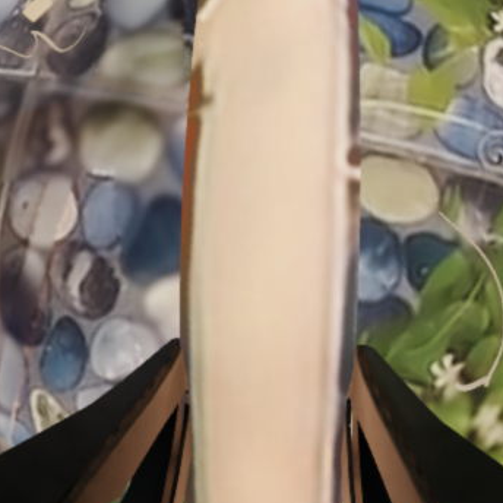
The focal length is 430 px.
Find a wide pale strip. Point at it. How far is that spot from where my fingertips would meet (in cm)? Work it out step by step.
Where the fingertips would meet: at (267, 366), depth ≈ 9.6 cm
Wide pale strip: at (284, 152), depth ≈ 8.9 cm
Ahead = object depth − fingertip depth = 8.9 − 9.6 = -0.7 cm
Right of the fingertips ≈ 0.4 cm
Down from the fingertips ≈ -4.8 cm
Distance = √(ahead² + right² + down²) = √((-0.7)² + 0.4² + (-4.8)²) = 4.9 cm
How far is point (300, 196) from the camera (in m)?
0.09
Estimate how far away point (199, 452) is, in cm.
8.8
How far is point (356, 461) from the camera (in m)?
0.08
